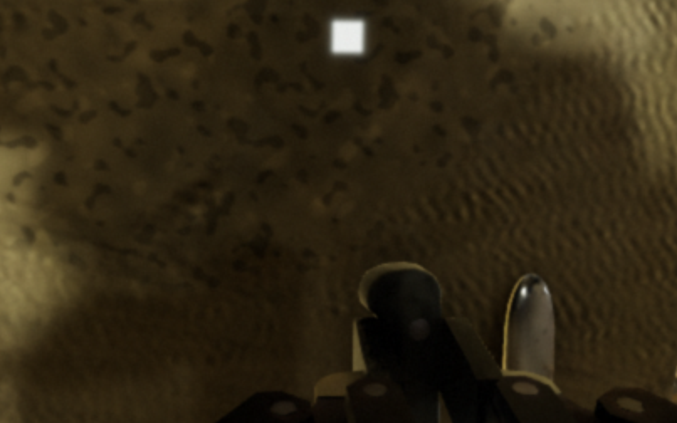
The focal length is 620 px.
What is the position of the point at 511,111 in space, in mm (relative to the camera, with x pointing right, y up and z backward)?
(53, 31, -190)

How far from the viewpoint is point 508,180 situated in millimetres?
195

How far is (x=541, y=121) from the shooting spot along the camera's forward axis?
19.1 cm

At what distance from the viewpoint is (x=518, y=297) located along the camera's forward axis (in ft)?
0.659

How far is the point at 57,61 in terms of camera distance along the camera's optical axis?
6.76 inches

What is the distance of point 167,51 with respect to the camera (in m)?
0.174

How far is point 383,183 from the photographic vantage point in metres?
0.191

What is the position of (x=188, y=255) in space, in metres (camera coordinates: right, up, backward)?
(-0.046, -0.013, -0.189)

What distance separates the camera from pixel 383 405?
11.7 cm

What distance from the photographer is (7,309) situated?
0.187m

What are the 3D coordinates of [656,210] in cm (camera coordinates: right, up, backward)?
(10.3, 0.1, -20.3)

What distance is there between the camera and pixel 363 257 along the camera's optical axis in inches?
7.70
